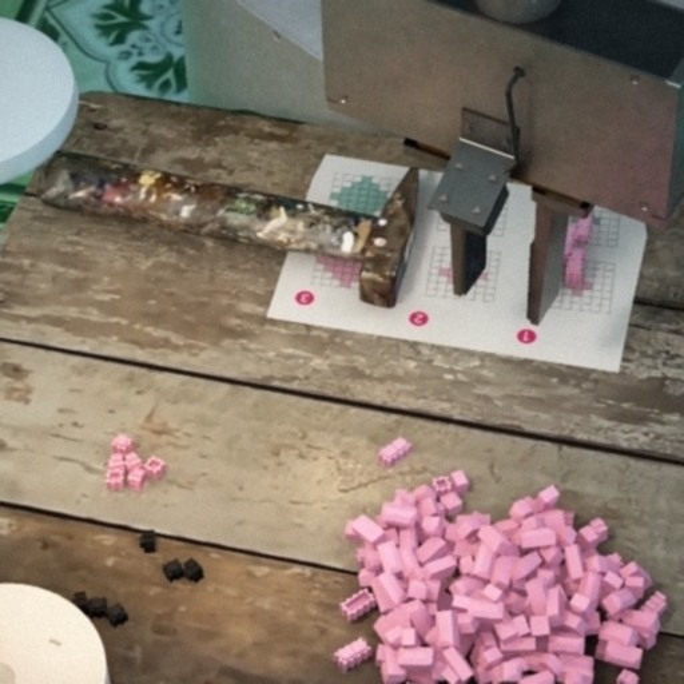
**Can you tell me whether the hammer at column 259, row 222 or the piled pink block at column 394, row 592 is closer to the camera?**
piled pink block

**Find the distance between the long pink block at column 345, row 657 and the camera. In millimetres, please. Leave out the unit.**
1021

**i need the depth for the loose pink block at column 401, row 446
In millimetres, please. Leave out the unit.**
1099

